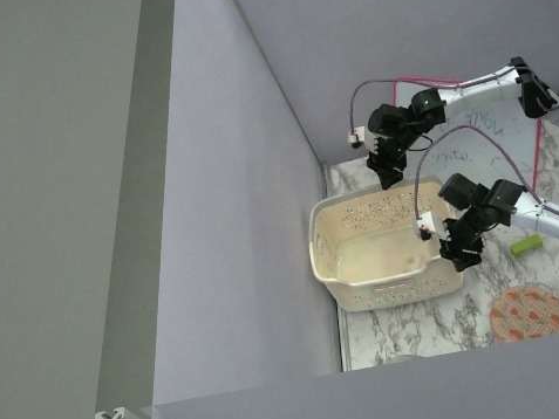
Straight-line distance, point 471,290 to point 546,366 in feet? Tell me briefly. That's roughly 3.4 ft.
How far is point 249,251 from where the picture was taken in feet? Tell me briefly. Roughly 4.5 ft from the viewpoint.
What's the range from the camera to point 471,290 in feet? Tell me briefly. About 5.9 ft.
Based on this photo, what's the distance between point 348,156 and point 300,334 in feet? Tell me briefly. The distance is about 2.7 ft.
Estimate the distance from the camera to point 546,366. I need it in feet. Tell me briefly. Around 2.5 ft.
Of point 336,54 and point 390,400, which is a longer way from the camera? Tell me briefly. I'd go with point 336,54.
